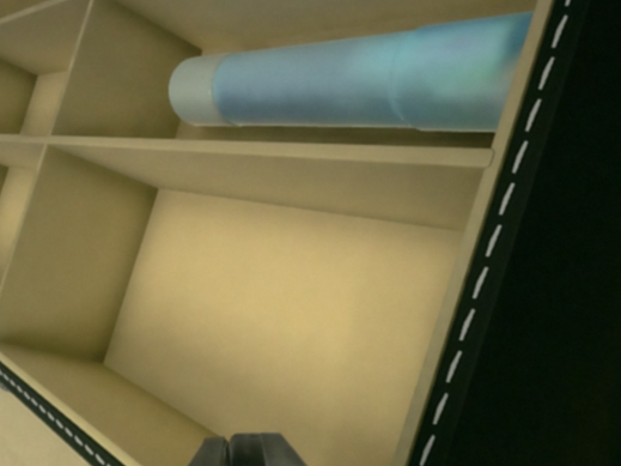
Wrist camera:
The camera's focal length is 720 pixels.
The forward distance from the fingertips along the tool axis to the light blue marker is 6.1 cm.
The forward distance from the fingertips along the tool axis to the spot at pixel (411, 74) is 6.7 cm.
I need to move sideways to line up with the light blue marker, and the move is 3.8 cm to the right.
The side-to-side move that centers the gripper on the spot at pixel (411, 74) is 3.1 cm to the right.
